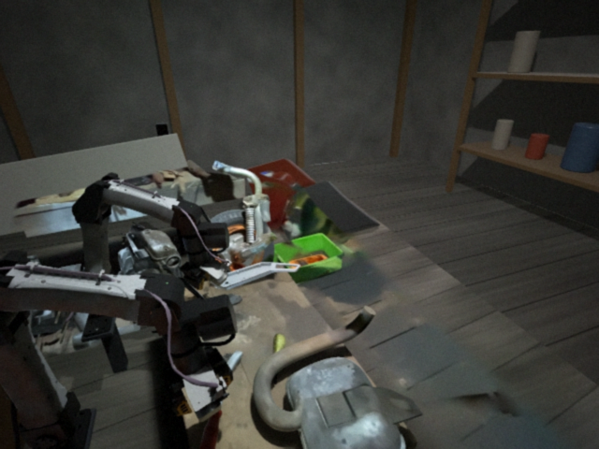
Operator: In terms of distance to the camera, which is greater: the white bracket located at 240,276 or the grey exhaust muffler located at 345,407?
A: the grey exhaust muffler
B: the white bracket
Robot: B: the white bracket
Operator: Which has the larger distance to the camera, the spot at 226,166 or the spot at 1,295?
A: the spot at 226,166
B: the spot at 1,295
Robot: A: the spot at 226,166
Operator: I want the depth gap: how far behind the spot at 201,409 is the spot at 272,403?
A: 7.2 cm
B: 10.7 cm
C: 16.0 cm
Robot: C: 16.0 cm
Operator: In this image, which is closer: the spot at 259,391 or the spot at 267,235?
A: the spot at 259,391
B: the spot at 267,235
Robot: A: the spot at 259,391
